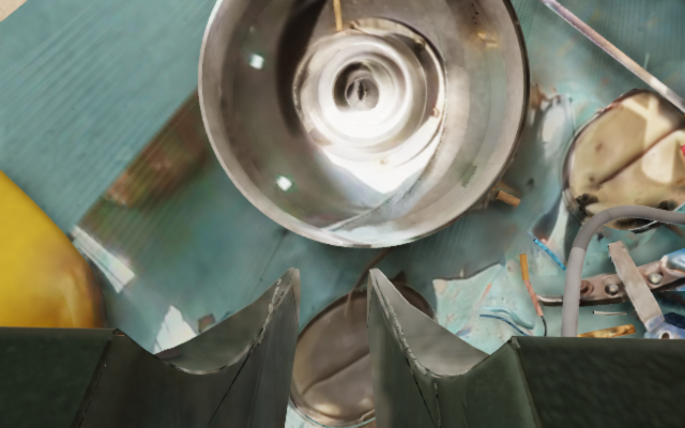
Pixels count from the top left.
* **distance from the spot at pixel [332, 28] to the grey cable at [592, 225]:** 144 millimeters
* **viewer distance to the grey cable at [592, 225]:** 201 millimeters
* **range to the spot at pixel [355, 242]:** 193 millimeters
* **the spot at pixel [410, 210] distance from lens:** 217 millimeters
* **the spot at pixel [288, 211] → the spot at pixel [149, 337] length:** 92 millimeters
* **measured distance the spot at pixel [307, 392] to the spot at pixel [676, 111]:** 221 millimeters
